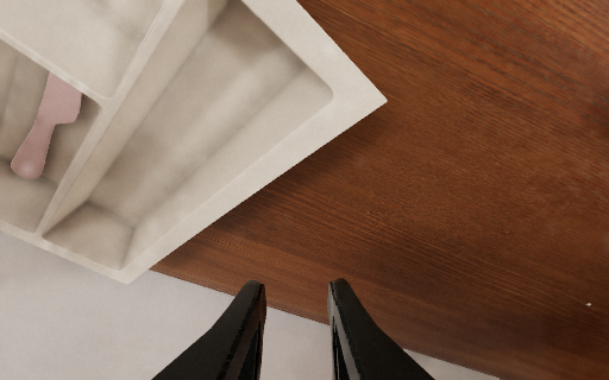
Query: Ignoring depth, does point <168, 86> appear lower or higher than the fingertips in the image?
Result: higher
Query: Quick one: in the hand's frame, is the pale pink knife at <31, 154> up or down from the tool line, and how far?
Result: 1.7 cm down
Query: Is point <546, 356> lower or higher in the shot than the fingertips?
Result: lower
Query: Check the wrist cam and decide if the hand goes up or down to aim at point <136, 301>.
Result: down
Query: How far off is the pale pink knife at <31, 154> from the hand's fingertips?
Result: 27.8 cm
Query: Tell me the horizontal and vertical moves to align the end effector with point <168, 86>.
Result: 8.7 cm to the left, then 4.5 cm up
